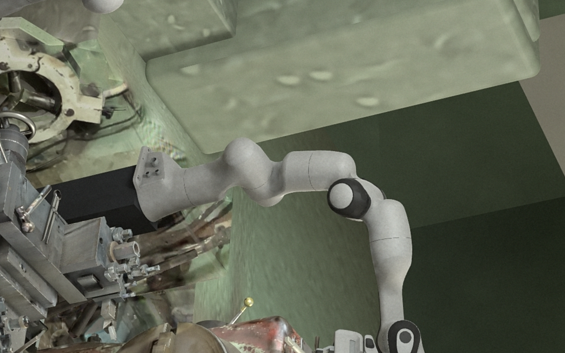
Question: Distance from camera: which is greater, the steel ball peen hammer at (29, 229) or point (398, 227)?
Answer: point (398, 227)

Question: Judge whether point (181, 157) lies more than 10 m away from the camera. Return a boolean.
Answer: false

Question: Which one is deeper in the image, the steel spring caliper at (50, 214) or point (158, 164)?
Answer: point (158, 164)

Question: Compute the norm of the vector from the steel ball peen hammer at (29, 229) to the steel spring caliper at (50, 214).
Answer: 0.14 m

